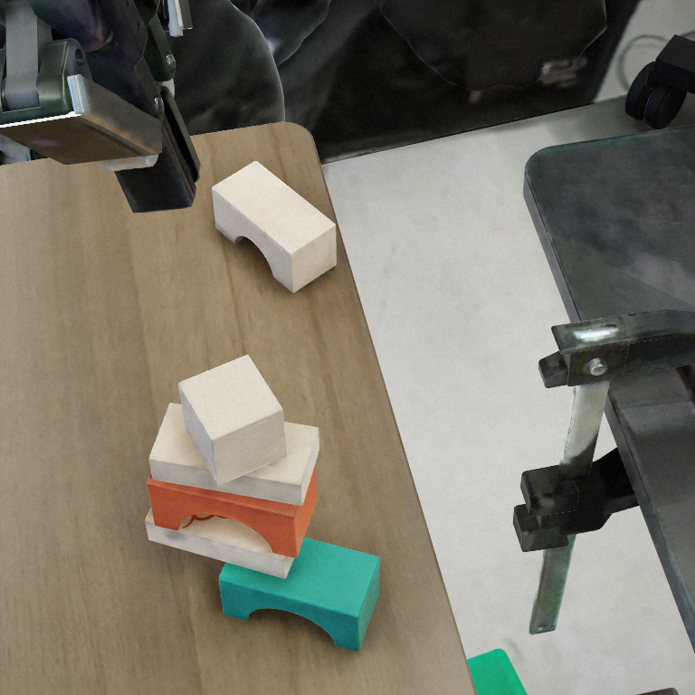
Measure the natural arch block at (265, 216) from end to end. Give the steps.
True size ≈ 6.9 cm
Edge pixels: (222, 180), (328, 270)
Size in pixels = sqrt((328 - 222)^2 + (270 - 180)^2) = 139 px
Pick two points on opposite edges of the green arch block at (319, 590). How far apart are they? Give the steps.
True size ≈ 6.4 cm
Edge pixels: (224, 564), (375, 606)
Size in pixels = sqrt((375 - 224)^2 + (606 - 564)^2) = 157 px
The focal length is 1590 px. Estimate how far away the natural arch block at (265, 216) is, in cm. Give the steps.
Depth = focal length * true size / size in pixels = 1590 * 6.9 / 139 = 78.9 cm
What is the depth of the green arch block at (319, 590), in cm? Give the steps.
Depth = focal length * true size / size in pixels = 1590 * 6.4 / 157 = 64.8 cm
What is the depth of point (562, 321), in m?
1.688
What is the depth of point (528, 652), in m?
1.434
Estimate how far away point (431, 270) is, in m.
1.740
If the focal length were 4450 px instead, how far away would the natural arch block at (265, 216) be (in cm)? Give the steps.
Depth = focal length * true size / size in pixels = 4450 * 6.9 / 139 = 220.9 cm
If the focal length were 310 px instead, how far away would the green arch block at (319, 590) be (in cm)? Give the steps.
Depth = focal length * true size / size in pixels = 310 * 6.4 / 157 = 12.6 cm
